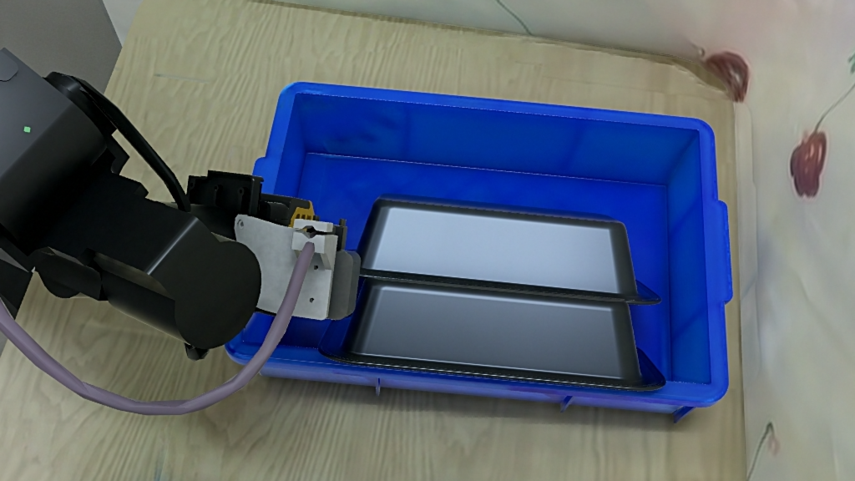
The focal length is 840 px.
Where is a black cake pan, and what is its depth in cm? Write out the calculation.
Location: (468, 258)
Endpoints: (361, 234), (631, 260)
Size in the image = sqrt((631 - 361)^2 + (260 - 234)^2) = 271 px
True size: about 20.3 cm
Distance = focal length * true size / size in the image = 840 * 20.3 / 271 = 62.9 cm
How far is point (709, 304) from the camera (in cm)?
64.0
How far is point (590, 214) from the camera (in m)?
0.693
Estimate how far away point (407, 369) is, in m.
0.587
